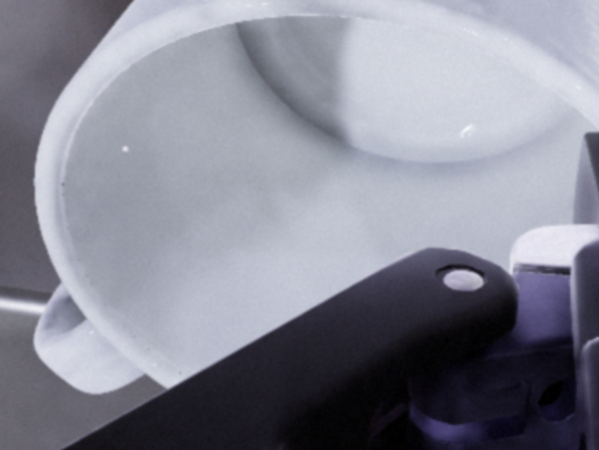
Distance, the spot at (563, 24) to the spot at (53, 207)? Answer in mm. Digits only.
73
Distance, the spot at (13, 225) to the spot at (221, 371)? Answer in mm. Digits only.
357
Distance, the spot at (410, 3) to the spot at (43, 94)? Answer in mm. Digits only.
302
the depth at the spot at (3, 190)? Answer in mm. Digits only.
436
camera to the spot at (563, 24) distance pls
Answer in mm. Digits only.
129
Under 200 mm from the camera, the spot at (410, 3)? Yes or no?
yes
